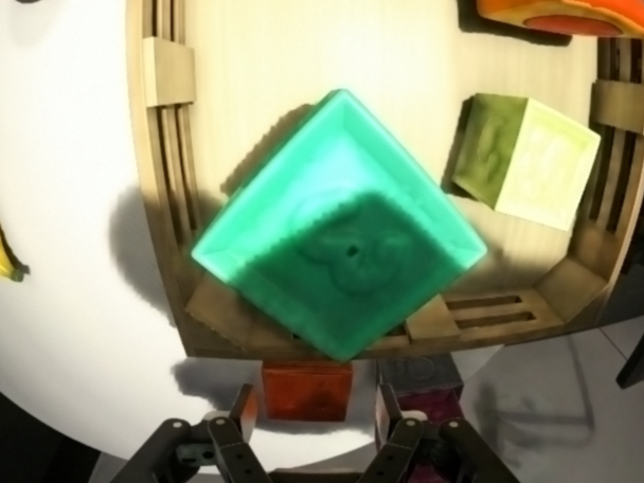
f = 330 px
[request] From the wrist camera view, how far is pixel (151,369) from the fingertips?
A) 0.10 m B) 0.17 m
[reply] B) 0.17 m
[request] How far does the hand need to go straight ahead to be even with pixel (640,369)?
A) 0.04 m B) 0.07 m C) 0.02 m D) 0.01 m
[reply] B) 0.07 m
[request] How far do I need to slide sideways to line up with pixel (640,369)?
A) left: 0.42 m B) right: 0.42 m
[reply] B) right: 0.42 m
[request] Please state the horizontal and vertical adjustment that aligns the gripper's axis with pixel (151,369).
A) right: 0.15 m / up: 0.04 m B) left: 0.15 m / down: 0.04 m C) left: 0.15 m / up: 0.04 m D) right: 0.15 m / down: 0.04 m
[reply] B) left: 0.15 m / down: 0.04 m
